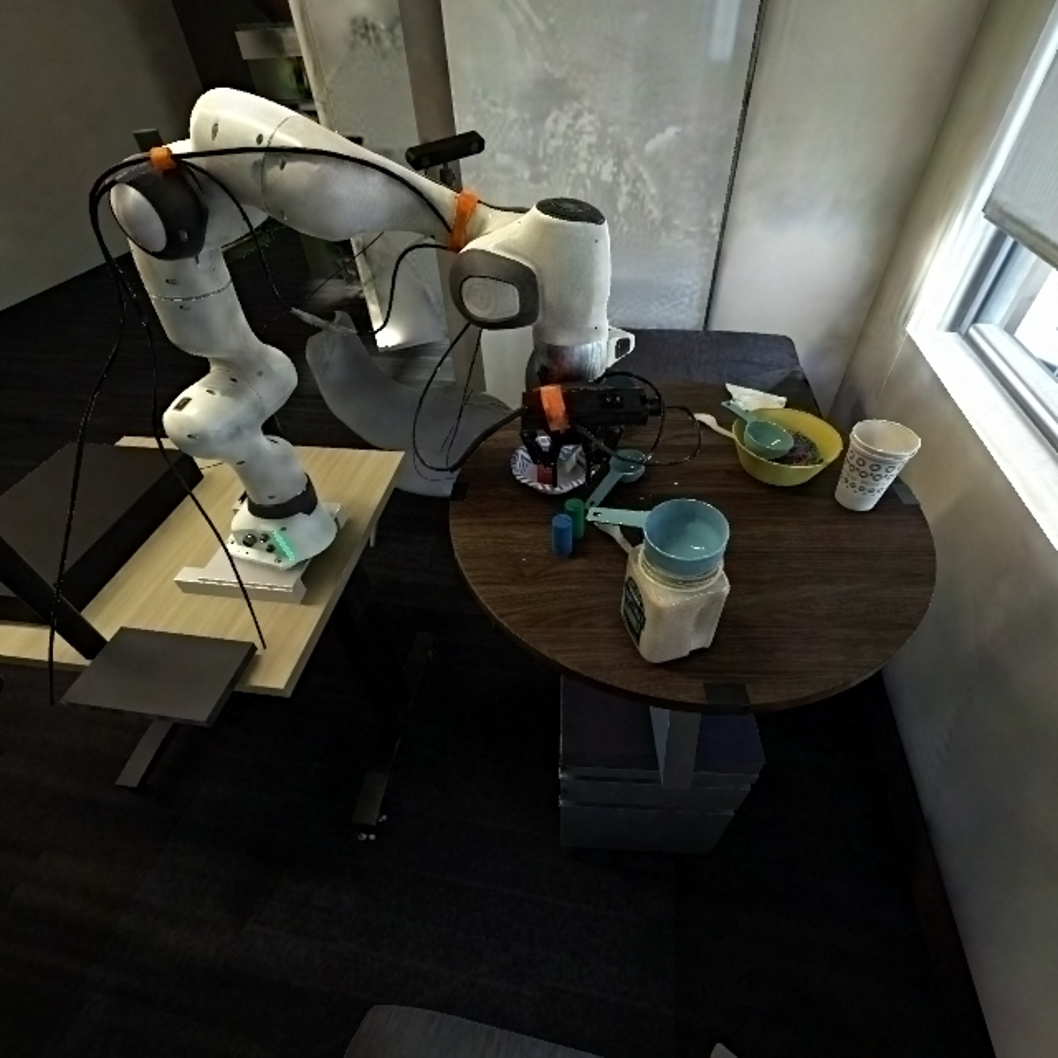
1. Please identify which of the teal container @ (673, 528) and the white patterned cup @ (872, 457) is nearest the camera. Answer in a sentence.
That's the teal container.
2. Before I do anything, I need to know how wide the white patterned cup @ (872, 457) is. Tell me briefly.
Somewhere near 8.0 centimetres.
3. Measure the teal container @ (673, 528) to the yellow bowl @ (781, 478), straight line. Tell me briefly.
35.5 centimetres
